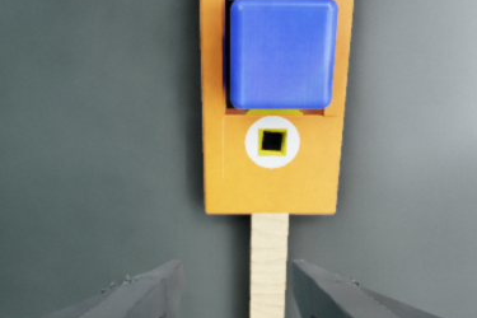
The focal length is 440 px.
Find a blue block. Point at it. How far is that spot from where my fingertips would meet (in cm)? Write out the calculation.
Where the fingertips would meet: pixel (235, 268), depth ≈ 15.9 cm
Blue block: pixel (303, 37), depth ≈ 16.1 cm
Ahead = object depth − fingertip depth = 16.1 − 15.9 = 0.2 cm
Right of the fingertips ≈ 2.5 cm
Down from the fingertips ≈ -8.4 cm
Straight-line distance = √(ahead² + right² + down²) = √(0.2² + 2.5² + (-8.4)²) = 8.8 cm
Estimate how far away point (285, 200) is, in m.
0.212
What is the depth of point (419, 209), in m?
0.229
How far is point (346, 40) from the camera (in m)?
0.186
